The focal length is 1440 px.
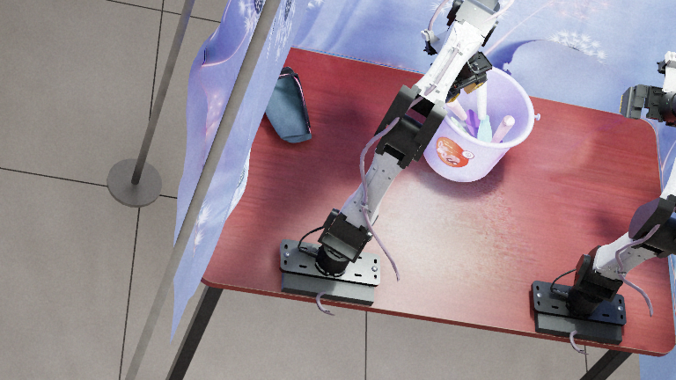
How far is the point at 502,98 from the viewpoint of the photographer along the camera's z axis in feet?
9.790

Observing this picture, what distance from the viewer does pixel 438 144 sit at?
2930 mm

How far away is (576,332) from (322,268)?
1.741ft

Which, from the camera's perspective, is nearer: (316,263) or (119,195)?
(316,263)

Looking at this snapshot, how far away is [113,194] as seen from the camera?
3.606 m

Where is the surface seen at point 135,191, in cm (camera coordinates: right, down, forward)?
(-51.2, 0.3, 362.6)

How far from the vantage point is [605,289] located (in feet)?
9.277

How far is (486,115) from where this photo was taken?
9.850 ft

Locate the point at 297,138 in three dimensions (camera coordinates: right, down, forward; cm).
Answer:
(-8.3, -10.5, 291.3)

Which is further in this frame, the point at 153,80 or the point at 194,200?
the point at 153,80

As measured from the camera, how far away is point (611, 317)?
2.887 metres

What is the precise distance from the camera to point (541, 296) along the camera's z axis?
2.863m

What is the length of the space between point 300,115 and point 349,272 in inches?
14.53

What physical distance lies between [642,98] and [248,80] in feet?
3.157

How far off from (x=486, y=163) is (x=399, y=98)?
530 mm

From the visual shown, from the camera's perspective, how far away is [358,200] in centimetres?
261.7

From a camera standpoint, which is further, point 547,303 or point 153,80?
point 153,80
